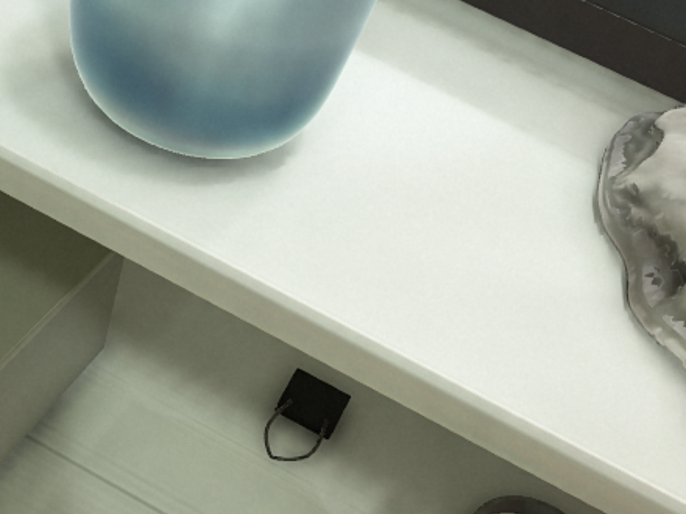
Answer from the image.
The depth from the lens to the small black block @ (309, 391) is 62.2 centimetres.
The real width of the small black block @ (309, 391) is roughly 3.8 centimetres.
